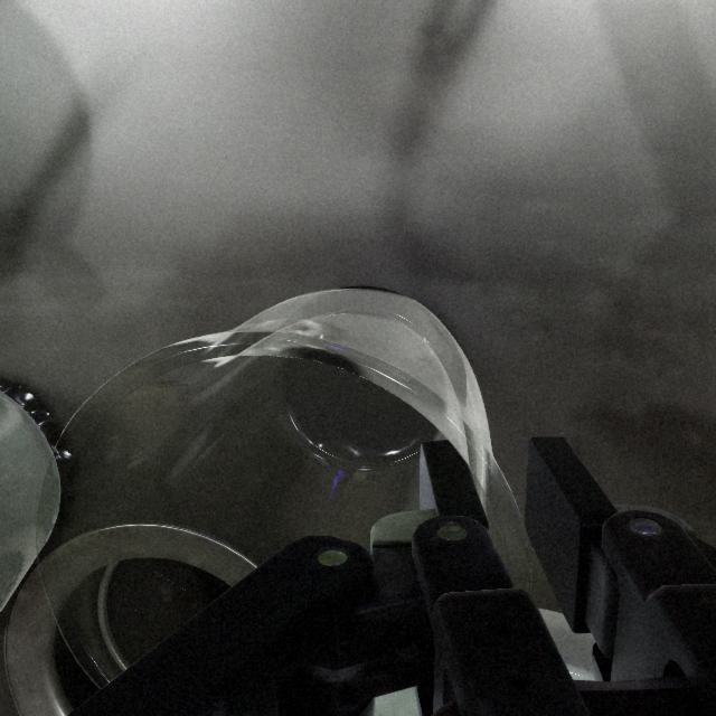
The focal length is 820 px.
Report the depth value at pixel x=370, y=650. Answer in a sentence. It's 11.6 cm away.
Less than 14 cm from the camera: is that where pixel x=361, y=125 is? no
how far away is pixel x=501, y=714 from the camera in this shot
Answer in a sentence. The camera is 7.8 cm from pixel x=501, y=714.
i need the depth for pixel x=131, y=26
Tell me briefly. Around 23.2 cm.
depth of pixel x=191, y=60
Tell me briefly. Approximately 23.3 cm.
